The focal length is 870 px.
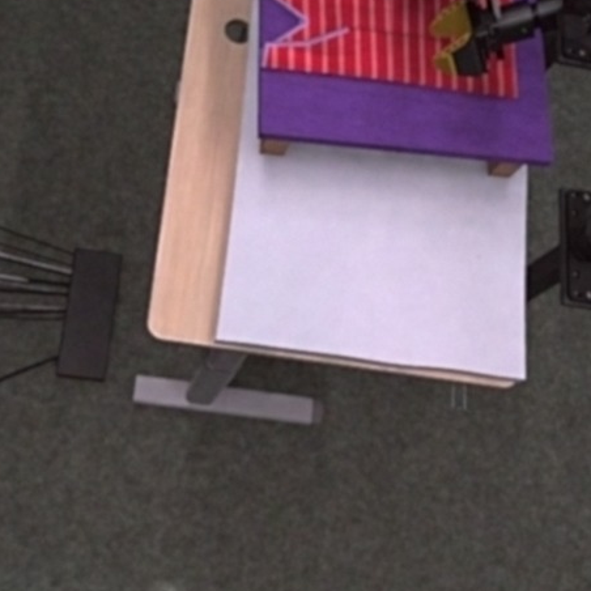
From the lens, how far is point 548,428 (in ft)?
6.84

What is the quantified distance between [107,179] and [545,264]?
1.01 meters

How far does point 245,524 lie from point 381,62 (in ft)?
3.31

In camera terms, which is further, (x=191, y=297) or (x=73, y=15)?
(x=73, y=15)

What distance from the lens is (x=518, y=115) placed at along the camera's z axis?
1.41 m

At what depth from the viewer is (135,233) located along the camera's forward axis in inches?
78.51

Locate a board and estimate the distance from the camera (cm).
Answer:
(352, 118), 133.9 cm

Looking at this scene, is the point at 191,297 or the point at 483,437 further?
the point at 483,437

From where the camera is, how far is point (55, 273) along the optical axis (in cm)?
192.4

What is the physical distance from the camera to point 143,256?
78.02 inches

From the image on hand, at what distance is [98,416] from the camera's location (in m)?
1.85

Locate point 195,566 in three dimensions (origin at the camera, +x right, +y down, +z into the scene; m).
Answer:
(-0.209, 0.566, 1.808)

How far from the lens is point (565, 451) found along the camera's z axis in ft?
6.82

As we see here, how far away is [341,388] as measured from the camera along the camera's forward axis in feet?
6.55

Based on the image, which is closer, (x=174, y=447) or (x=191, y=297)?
(x=191, y=297)

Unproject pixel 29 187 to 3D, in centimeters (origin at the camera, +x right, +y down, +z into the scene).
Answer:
(-60.3, -24.4, 196.9)

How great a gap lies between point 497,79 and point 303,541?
1.04 meters

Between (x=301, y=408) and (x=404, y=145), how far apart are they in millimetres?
763
